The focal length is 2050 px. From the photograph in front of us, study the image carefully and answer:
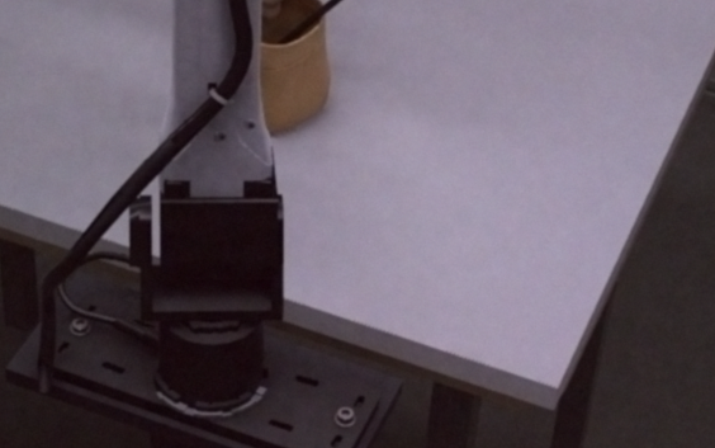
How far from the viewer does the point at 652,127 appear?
4.862ft

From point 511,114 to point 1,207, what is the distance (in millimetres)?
370

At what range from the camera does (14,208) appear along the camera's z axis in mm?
1377

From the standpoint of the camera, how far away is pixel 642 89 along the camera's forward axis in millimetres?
1514

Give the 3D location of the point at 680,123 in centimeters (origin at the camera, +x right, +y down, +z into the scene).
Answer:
(23.4, -7.3, 148.7)

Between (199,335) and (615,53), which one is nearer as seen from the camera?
(199,335)

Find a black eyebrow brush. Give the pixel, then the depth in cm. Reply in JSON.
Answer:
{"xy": [299, 28], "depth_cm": 142.7}

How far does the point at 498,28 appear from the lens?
155.9 cm

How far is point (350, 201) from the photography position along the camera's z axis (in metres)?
1.403

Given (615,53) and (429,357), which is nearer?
(429,357)

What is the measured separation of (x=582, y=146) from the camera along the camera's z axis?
1.461 meters

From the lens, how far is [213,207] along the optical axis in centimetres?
114.6

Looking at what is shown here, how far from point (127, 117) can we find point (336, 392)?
317 mm

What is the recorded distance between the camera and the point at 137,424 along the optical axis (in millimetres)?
1234

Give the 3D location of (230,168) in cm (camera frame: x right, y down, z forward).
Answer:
(-7.0, -3.1, 113.8)

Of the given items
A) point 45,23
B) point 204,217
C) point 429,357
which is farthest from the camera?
point 45,23

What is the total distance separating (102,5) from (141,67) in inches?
3.17

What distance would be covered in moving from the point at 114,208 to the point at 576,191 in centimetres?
42.6
